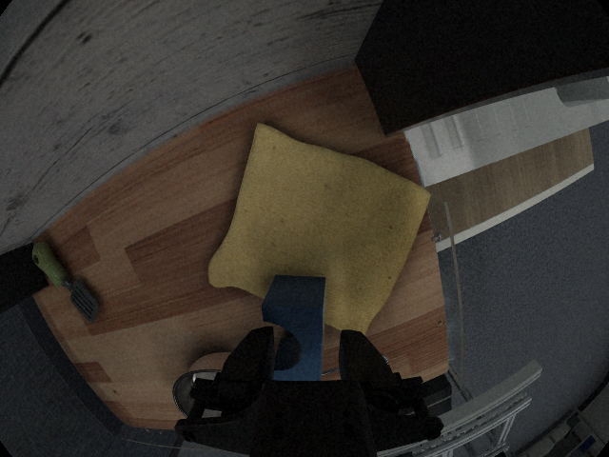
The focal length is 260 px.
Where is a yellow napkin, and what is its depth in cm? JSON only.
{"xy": [337, 192], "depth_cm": 13.7}
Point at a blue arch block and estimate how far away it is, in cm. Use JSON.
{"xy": [303, 310], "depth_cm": 11.7}
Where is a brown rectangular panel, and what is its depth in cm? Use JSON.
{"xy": [515, 211], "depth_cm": 26.6}
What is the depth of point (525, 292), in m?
0.835
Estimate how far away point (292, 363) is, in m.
0.136
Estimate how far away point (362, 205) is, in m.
0.138
